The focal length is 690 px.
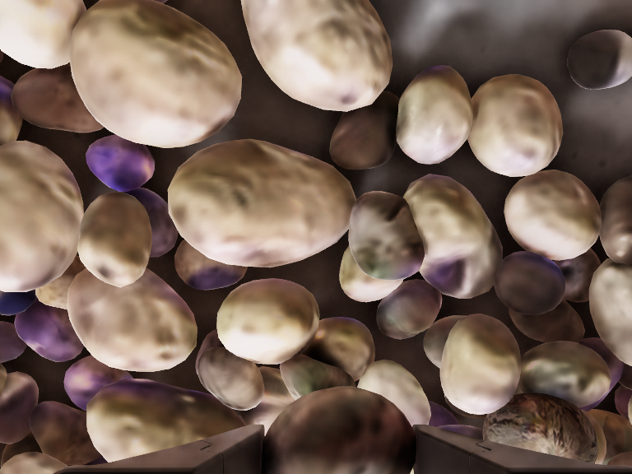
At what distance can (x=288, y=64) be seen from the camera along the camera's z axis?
0.28m

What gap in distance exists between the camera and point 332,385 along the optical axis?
31.4 centimetres

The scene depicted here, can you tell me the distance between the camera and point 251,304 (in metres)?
0.30

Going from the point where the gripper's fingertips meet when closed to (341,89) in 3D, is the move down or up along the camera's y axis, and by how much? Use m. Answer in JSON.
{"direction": "up", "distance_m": 0.116}

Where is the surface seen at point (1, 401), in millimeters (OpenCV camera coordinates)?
(-162, 85, 356)

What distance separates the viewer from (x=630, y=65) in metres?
0.29

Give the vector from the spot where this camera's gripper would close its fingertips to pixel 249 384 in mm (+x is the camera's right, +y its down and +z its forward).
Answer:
(-39, 11, 121)

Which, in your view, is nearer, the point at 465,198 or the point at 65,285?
the point at 465,198

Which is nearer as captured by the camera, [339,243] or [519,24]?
[519,24]

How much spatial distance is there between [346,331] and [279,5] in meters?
0.15

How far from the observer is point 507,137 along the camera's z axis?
0.29 metres

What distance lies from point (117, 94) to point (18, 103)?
59mm

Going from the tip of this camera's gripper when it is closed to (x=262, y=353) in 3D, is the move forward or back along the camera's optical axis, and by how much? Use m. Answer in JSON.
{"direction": "forward", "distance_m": 0.115}

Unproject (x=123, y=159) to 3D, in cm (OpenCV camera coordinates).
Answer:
(-8.5, -3.5, 30.7)

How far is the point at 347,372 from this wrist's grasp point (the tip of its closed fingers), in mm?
129

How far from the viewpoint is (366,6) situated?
272 millimetres

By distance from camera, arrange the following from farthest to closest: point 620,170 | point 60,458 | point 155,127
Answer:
point 60,458, point 620,170, point 155,127

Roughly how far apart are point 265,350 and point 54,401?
0.15m

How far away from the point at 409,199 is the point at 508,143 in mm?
47

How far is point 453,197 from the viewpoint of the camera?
0.967 ft

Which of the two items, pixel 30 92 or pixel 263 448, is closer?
pixel 263 448

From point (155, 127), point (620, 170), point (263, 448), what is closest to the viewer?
point (263, 448)

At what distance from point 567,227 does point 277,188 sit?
0.13 metres

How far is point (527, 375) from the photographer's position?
309 mm

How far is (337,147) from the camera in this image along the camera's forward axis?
307 mm

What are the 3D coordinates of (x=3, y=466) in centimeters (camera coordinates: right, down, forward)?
(-15.0, 11.0, 33.2)

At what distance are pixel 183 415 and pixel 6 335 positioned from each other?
0.10 meters
